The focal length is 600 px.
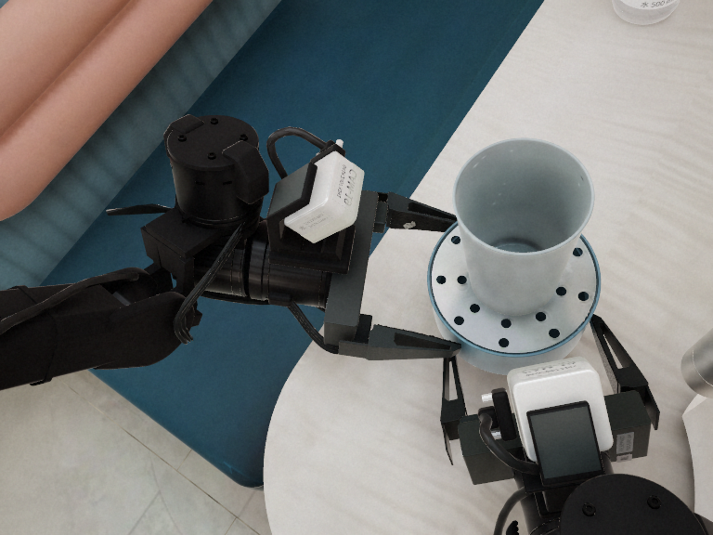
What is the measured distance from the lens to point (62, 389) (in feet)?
4.576

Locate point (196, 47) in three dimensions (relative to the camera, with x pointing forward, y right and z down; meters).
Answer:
(1.071, -0.285, -0.390)

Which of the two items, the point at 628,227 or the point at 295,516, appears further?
the point at 628,227

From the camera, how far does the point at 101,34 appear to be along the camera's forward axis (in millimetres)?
883

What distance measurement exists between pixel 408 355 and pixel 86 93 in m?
0.701

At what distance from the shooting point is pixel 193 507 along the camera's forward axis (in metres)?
1.224

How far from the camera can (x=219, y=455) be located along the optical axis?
2.725 feet

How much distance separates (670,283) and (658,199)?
3.21 inches

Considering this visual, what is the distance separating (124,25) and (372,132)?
411mm

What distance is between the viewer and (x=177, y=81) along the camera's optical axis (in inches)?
42.06

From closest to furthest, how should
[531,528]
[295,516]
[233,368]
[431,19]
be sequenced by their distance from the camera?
1. [531,528]
2. [295,516]
3. [233,368]
4. [431,19]

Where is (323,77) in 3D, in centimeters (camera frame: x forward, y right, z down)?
(108.4, -5.9, -34.2)

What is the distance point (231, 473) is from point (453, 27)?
83.0 cm

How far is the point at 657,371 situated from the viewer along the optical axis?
47.2 centimetres

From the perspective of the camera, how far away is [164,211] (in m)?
0.452

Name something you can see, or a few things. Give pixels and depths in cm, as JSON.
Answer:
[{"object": "grey cup", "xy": [528, 213], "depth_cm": 40.1}, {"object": "blue grey round drip tray", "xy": [467, 350], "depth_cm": 42.1}]

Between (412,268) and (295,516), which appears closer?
(295,516)

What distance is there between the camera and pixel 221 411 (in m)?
0.853
